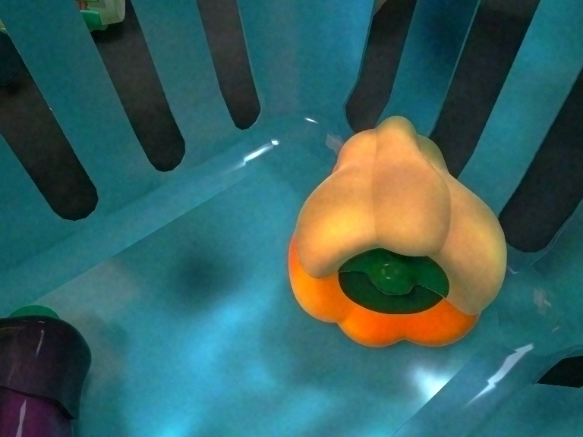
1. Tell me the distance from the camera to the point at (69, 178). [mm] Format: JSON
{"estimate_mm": 173}
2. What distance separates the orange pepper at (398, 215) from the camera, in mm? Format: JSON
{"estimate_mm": 93}
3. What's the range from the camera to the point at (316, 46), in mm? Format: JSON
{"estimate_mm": 164}
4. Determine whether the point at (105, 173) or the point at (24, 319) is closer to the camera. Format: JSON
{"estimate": "point at (24, 319)"}
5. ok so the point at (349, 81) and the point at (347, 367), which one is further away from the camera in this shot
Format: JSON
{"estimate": "point at (349, 81)"}
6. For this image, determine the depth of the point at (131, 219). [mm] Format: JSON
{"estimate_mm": 154}
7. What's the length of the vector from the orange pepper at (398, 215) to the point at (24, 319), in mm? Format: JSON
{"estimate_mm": 85}
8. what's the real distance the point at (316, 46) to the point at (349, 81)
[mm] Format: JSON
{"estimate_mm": 17}
